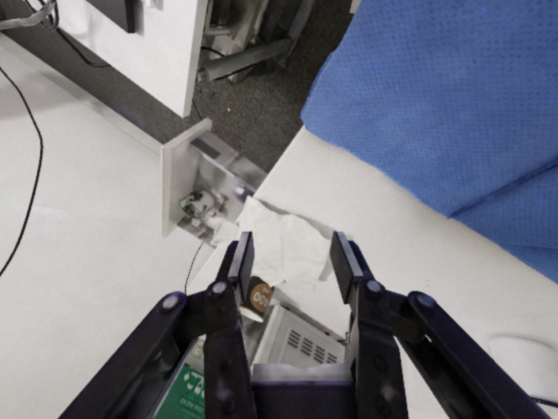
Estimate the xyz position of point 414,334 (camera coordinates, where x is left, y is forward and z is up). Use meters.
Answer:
(-0.057, 0.079, -0.051)

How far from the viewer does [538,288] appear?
0.744ft

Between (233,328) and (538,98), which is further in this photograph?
(538,98)

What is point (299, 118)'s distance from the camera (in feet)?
3.525

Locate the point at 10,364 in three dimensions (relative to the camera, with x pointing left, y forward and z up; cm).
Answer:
(120.8, 93.9, -68.7)

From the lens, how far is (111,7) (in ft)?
1.012

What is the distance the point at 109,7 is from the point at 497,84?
0.550m

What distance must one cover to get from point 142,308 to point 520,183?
160.6 centimetres

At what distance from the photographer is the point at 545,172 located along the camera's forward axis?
142mm

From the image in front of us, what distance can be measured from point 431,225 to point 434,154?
0.102 metres

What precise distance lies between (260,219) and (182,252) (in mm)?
1342

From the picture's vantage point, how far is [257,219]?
0.327 metres

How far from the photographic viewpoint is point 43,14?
0.183 metres

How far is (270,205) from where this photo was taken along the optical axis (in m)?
0.315

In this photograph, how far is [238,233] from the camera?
0.404 meters

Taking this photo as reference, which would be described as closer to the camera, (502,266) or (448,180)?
(448,180)

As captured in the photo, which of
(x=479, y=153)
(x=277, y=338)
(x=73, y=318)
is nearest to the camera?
(x=479, y=153)

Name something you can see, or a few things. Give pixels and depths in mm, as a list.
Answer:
- white paper towel (256, 265): 475 mm
- crumpled white towels (284, 245): 355 mm
